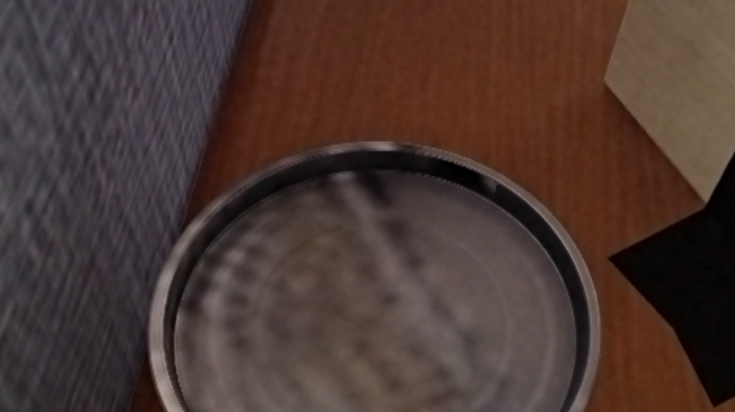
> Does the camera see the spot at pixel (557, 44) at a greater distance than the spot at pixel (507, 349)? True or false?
True
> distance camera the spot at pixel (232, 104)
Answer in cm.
23.0 centimetres
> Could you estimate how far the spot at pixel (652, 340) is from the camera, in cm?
18.6 centimetres
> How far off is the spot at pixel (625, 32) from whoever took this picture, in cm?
21.8 centimetres
